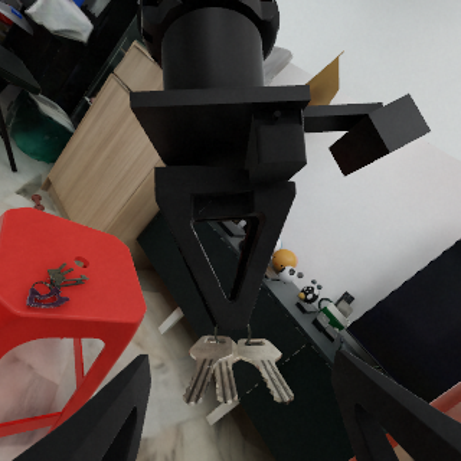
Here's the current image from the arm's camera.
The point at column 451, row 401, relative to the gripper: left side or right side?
Right.
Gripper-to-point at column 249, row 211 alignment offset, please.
Right: 0.3 in, then up: 1.7 in.
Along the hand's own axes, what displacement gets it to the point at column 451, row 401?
Right: 6.6 in, then down: 4.2 in, then forward: 2.7 in.
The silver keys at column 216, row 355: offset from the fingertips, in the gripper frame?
Left: 0.3 in, then down: 0.8 in, then forward: 1.0 in.
